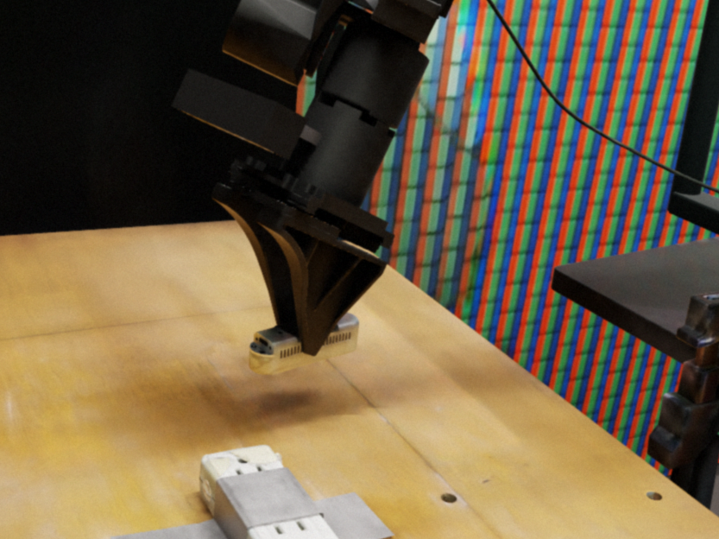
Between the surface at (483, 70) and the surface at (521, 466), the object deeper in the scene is the surface at (483, 70).
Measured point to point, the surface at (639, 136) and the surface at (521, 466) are 920 millimeters apart.
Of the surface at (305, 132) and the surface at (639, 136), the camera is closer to the surface at (305, 132).
